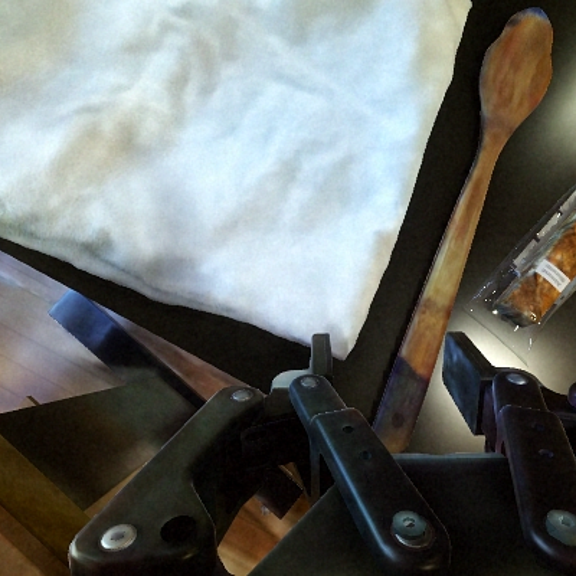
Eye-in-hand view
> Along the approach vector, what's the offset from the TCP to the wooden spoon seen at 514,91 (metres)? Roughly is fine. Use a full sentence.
Projected onto the approach axis, the distance from the fingertips to the wooden spoon seen at 514,91 comes to 0.15 metres.
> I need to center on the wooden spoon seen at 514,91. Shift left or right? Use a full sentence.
The side of the gripper that the wooden spoon seen at 514,91 is on is the right.
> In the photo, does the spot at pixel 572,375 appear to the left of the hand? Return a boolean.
False
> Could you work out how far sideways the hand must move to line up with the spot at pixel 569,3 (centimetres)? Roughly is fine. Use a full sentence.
Seen from the wrist camera, the spot at pixel 569,3 is offset from the fingertips by 15 centimetres right.
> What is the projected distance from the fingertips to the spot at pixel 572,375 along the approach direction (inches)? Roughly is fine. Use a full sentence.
The axial distance from the jaws to the spot at pixel 572,375 is 3 inches.
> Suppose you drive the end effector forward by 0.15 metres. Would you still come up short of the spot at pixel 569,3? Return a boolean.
True
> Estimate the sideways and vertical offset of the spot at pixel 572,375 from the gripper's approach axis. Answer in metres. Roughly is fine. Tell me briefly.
Move 0.13 metres right and 0.06 metres down.
